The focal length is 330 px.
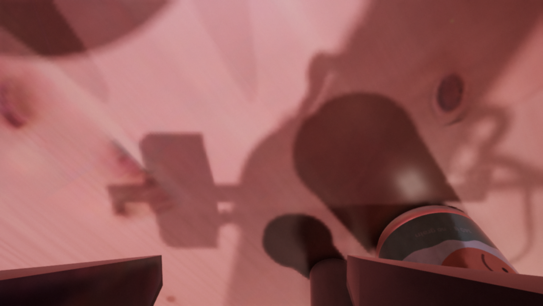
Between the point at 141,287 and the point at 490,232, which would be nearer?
the point at 141,287

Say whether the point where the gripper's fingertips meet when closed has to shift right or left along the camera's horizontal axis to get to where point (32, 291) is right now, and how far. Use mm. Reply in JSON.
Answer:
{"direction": "left", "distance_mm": 35}

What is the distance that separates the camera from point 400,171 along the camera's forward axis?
0.160 meters

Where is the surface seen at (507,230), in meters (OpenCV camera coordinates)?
(0.125, 0.041, 0.176)

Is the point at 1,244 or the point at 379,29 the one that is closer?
the point at 379,29

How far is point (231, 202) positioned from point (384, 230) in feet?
0.263

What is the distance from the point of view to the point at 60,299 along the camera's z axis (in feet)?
0.204

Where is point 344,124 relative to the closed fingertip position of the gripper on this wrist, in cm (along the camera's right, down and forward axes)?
(3.8, -4.8, 4.1)

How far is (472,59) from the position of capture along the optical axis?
0.446 feet

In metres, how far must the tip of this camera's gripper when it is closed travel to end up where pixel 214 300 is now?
0.110

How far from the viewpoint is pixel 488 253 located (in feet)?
0.448

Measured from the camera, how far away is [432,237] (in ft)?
0.483

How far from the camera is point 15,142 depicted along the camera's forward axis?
15.2 cm

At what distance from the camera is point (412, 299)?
66 mm

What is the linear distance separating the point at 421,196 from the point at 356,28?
0.294 ft

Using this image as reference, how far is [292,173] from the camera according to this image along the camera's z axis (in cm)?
16.0

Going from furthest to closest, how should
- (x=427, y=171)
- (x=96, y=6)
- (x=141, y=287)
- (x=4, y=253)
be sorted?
(x=4, y=253) → (x=427, y=171) → (x=96, y=6) → (x=141, y=287)

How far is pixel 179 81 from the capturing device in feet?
0.458

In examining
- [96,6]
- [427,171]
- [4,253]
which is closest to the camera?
[96,6]

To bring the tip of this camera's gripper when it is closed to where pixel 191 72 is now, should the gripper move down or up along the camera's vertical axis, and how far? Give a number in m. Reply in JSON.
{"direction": "up", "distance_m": 0.069}

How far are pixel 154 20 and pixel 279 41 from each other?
0.161ft

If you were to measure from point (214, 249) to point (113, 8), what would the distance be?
4.87 inches

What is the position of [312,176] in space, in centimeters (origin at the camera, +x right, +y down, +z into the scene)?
(2.0, 1.1, 16.1)

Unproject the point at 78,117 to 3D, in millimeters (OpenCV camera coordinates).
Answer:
(-85, -15, 147)

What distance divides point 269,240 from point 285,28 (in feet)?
0.352

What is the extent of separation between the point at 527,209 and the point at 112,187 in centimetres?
20.9
